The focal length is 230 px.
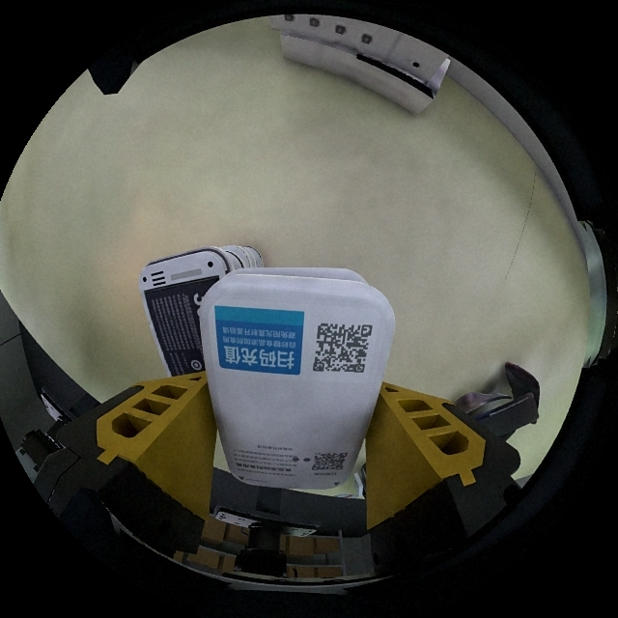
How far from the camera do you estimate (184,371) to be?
0.117m

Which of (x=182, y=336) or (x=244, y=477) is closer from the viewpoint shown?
(x=244, y=477)

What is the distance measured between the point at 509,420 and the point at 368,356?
0.282 metres

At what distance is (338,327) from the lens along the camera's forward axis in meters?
0.061

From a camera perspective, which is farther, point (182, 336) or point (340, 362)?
point (182, 336)

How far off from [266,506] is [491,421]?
43.0 centimetres

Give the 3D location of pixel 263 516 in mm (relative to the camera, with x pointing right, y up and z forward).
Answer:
(-86, -390, 291)

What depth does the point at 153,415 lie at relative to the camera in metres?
0.046

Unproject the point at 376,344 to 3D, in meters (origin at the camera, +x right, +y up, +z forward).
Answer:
(0.020, -0.010, 0.063)

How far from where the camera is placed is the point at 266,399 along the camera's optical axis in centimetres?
6.8

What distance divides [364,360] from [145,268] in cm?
11.6

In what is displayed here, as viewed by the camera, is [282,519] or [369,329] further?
[282,519]

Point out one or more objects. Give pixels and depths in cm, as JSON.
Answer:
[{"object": "white housing", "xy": [392, 80], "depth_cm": 10.3}, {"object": "white rounded slab", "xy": [263, 374], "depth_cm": 6.5}, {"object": "black headband rig", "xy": [471, 401], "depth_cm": 19.4}]

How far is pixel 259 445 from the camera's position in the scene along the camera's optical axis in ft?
0.248

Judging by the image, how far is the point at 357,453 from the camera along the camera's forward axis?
0.259 ft

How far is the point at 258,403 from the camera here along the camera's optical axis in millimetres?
69

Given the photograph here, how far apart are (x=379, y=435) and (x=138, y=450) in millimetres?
74

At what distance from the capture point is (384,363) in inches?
2.59
